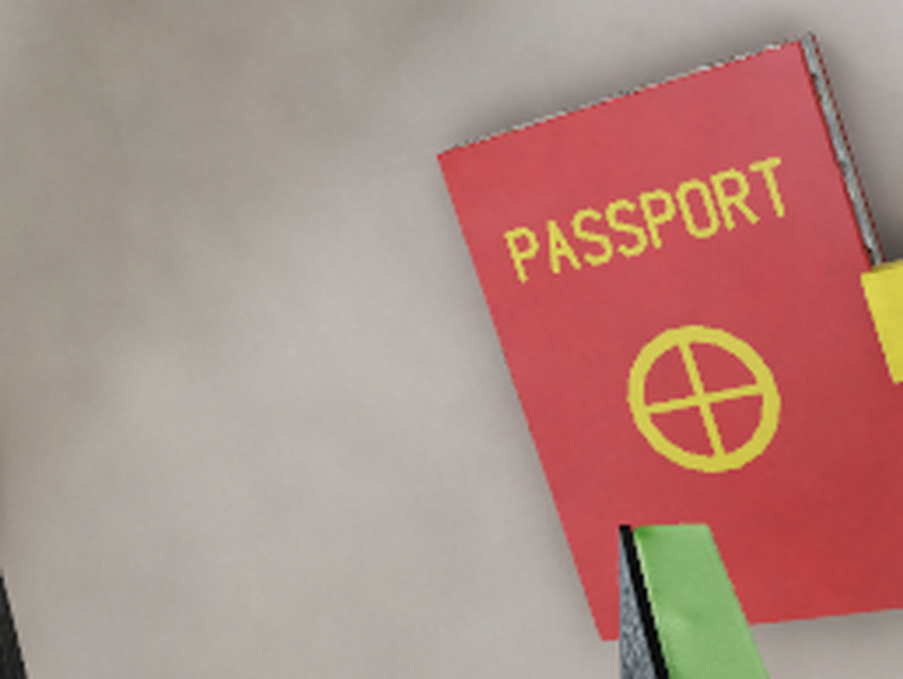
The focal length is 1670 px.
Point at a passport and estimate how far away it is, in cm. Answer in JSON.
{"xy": [775, 334], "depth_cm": 36.2}
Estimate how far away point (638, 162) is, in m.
0.368
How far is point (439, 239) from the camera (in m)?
0.415
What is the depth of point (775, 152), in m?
0.352
